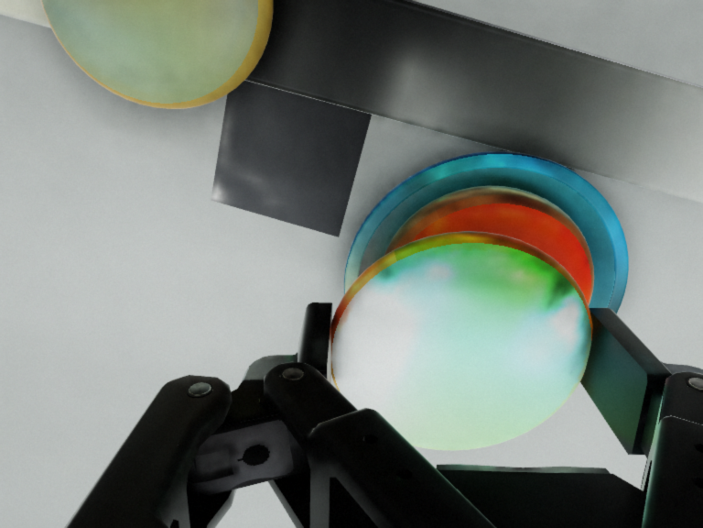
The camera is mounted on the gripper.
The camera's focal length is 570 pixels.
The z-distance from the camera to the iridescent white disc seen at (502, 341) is 15.1cm.
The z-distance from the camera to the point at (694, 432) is 9.4cm.
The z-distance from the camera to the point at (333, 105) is 18.4cm.
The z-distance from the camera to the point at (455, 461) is 25.2cm.
